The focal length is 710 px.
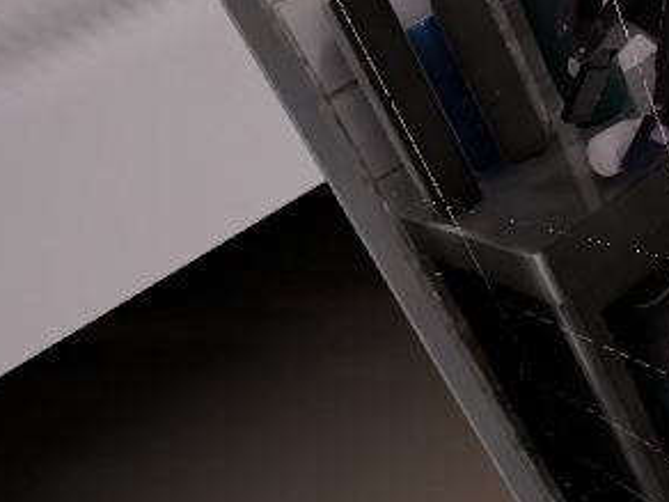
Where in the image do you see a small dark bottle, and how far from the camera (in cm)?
(489, 28), 49.1 cm

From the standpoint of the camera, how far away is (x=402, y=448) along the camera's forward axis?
2.073m

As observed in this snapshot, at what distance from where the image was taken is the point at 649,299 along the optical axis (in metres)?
0.473

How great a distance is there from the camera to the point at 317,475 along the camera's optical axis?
2.202 metres

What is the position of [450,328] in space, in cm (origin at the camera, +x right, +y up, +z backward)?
(10.6, -6.9, -61.4)

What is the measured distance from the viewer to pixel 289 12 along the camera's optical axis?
1.763ft

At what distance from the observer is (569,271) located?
387mm

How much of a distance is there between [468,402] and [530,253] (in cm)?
29.4

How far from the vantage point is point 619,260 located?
399mm

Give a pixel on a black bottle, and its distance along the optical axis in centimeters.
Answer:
(386, 58), 47.3 centimeters

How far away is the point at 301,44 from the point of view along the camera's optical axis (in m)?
0.543

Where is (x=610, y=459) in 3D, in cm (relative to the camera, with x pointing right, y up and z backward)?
(19.9, -15.1, -47.4)

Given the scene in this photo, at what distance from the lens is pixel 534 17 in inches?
19.66
